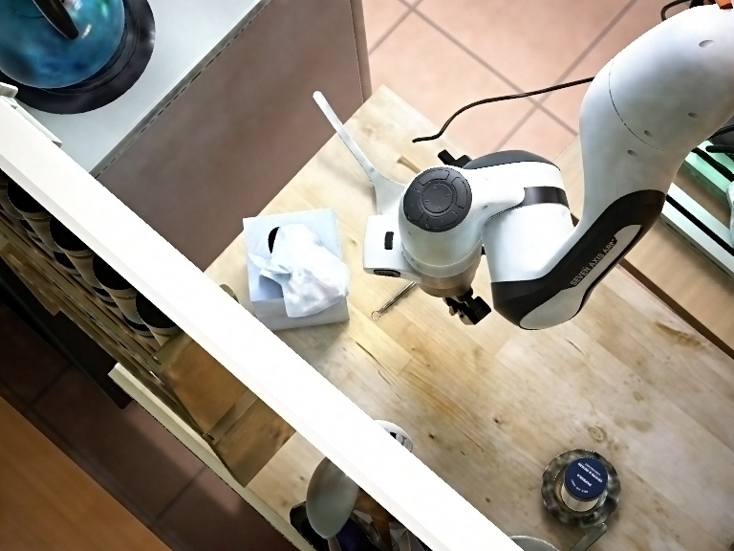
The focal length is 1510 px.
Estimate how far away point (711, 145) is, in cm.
194.7
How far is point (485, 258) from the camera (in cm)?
196.5
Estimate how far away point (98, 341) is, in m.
1.531
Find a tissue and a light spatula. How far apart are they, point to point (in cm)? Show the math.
Tissue: pixel (326, 273), depth ≈ 181.5 cm
Light spatula: pixel (391, 201), depth ≈ 199.1 cm
Difference in the image plane ≈ 12.5 cm
Depth difference = 199.1 − 181.5 = 17.6 cm
Straight-line distance = √(difference in the image plane² + depth difference²) = √(12.5² + 17.6²) = 21.6 cm
